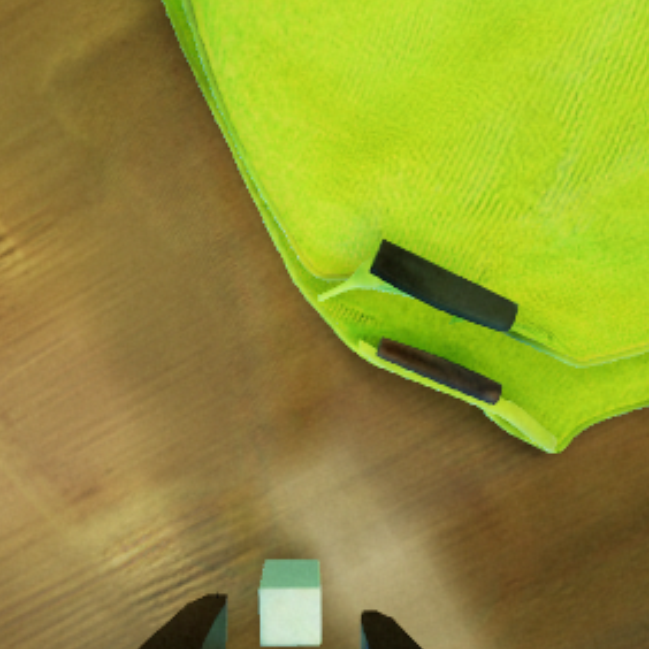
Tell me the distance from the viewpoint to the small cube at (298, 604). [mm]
133 mm.

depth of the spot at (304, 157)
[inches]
6.6 in.

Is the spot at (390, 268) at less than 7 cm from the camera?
Nope.

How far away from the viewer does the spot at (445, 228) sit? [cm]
16.5 cm.

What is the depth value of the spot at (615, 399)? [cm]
16.7 cm.

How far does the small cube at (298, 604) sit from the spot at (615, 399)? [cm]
14.6 cm.

